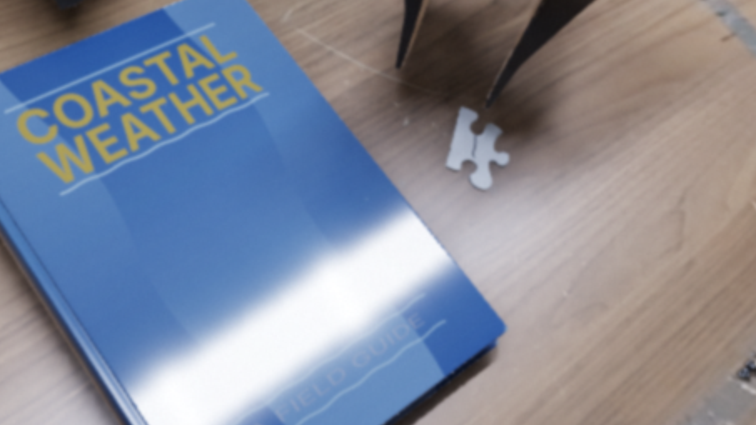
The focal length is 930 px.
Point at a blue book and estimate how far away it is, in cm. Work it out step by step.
Pixel: (231, 214)
Edges: (65, 336), (344, 123)
Apparent size = √((344 − 65)² + (336 − 123)²) = 351 px
Actual size ≈ 16.6 cm
Depth = focal length × actual size ÷ apparent size = 930 × 16.6 ÷ 351 = 44.0 cm
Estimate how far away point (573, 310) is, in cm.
48.4
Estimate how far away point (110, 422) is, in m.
0.400
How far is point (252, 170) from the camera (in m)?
0.454
